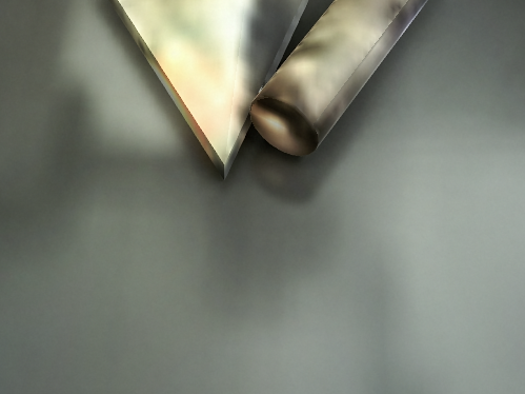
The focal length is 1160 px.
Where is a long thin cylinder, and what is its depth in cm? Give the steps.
Position in the image: (364, 35)
Endpoints: (303, 38), (364, 84)
Span in the image = √((364 - 303)² + (84 - 38)²) = 76 px
True span ≈ 2.4 cm
Depth = focal length × true span / span in the image = 1160 × 2.4 / 76 = 36.6 cm
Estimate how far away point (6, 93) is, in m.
0.372
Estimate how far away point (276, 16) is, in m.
0.377
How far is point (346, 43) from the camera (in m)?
0.353
